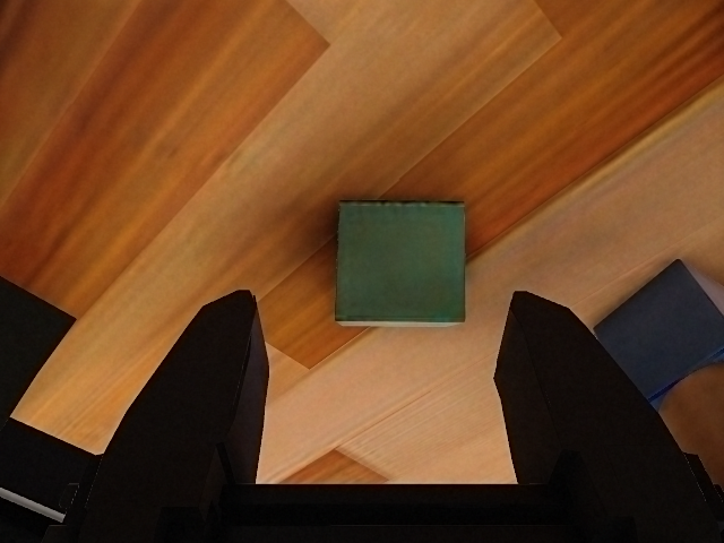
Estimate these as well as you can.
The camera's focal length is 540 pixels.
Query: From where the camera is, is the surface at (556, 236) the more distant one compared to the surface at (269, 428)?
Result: no
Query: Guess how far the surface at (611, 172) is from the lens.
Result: 12.0 cm
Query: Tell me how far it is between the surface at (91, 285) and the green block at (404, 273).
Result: 8.3 cm
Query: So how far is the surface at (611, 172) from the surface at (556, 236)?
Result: 1.9 cm
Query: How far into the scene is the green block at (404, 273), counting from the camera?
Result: 12.2 cm
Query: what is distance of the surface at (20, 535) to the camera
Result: 24.5 cm
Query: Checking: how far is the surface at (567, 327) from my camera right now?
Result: 10.0 cm
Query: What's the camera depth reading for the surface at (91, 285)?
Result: 14.2 cm
